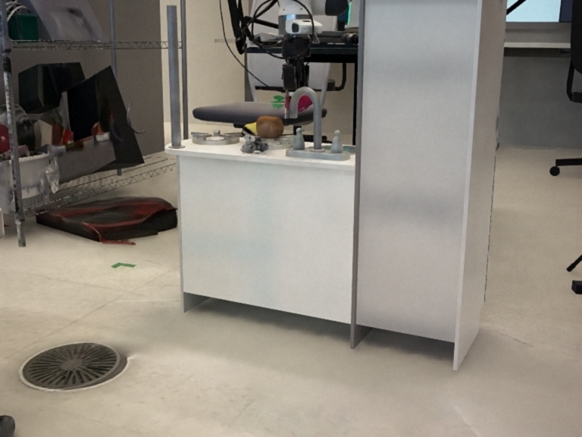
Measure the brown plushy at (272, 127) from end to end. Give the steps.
True size ~ 7.4 cm
Opposite edges: (256, 127), (284, 127)
Apparent size = 284 - 256 = 28 px
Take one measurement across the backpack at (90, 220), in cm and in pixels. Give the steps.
True size ~ 56.3 cm
Opposite edges: (36, 220), (177, 220)
Apparent size = 177 - 36 = 141 px
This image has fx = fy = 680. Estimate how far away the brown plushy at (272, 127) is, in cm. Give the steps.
Depth = focal length * true size / apparent size = 680 * 7.4 / 28 = 179.7 cm
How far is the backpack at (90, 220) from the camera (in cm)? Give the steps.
Depth = focal length * true size / apparent size = 680 * 56.3 / 141 = 271.5 cm
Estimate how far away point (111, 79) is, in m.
2.975
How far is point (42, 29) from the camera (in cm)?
249.5
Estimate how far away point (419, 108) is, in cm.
146.1
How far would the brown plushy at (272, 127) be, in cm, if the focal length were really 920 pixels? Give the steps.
Depth = focal length * true size / apparent size = 920 * 7.4 / 28 = 243.1 cm
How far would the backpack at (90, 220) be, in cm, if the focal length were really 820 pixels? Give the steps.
Depth = focal length * true size / apparent size = 820 * 56.3 / 141 = 327.4 cm
